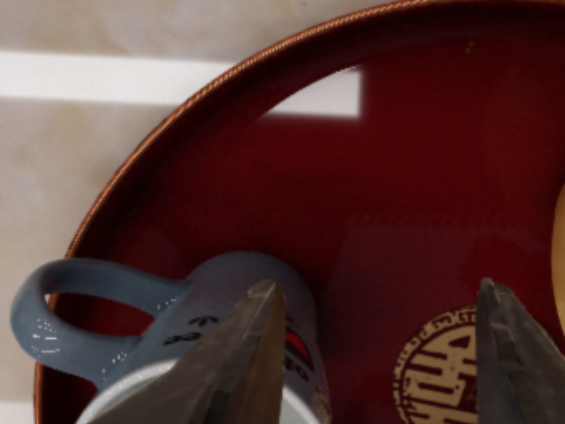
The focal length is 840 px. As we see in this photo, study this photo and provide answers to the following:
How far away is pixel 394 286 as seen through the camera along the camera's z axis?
305 mm

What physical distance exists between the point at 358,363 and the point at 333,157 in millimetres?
80

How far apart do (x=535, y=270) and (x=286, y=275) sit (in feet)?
0.29

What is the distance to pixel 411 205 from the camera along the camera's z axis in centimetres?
29.3

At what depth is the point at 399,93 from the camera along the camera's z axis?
0.28 meters

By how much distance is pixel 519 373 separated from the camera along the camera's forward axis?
0.337 feet

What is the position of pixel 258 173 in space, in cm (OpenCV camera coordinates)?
(-0.7, -1.3, 29.3)

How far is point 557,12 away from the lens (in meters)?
0.25

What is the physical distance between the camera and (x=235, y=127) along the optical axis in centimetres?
28.8

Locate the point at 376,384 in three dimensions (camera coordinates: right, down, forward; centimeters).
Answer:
(3.6, 6.4, 32.1)

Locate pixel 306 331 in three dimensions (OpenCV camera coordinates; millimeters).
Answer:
(9, 36, 263)

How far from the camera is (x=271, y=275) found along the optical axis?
0.940 feet

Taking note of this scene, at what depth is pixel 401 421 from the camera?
326 mm

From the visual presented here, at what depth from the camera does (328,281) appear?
30.6cm
